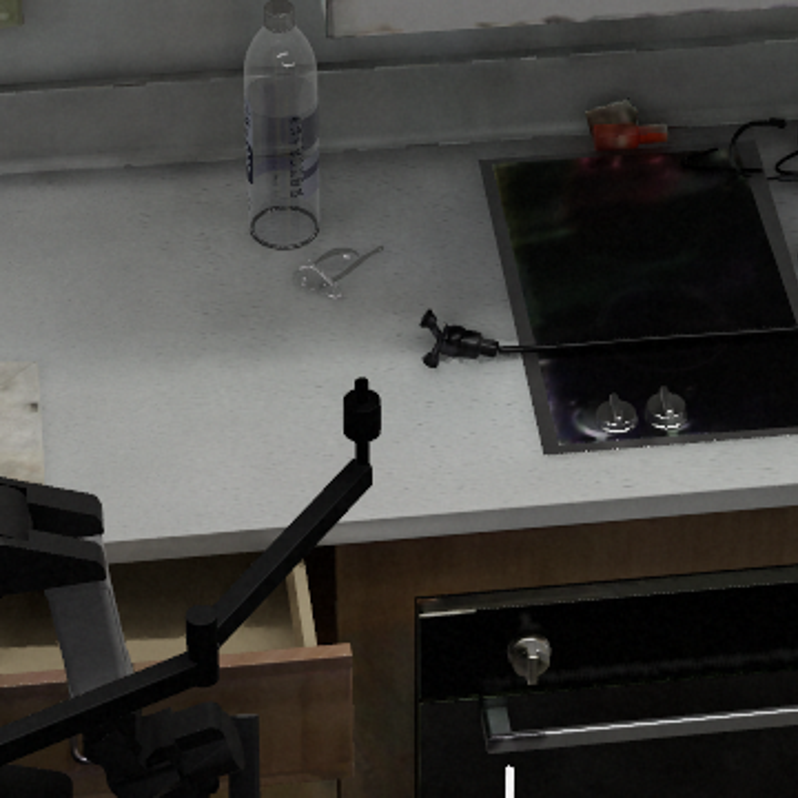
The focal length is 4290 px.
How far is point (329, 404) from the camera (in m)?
4.418
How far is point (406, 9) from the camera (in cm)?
394.7
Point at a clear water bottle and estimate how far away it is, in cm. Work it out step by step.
Location: (293, 147)
Edges: (246, 137), (318, 137)
Apparent size = 318 − 246 = 72 px
Actual size ≈ 7.6 cm
Depth = focal length × actual size / apparent size = 4290 × 7.6 / 72 = 452.8 cm
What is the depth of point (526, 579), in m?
4.408
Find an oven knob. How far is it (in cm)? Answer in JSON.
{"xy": [533, 661], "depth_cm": 440.3}
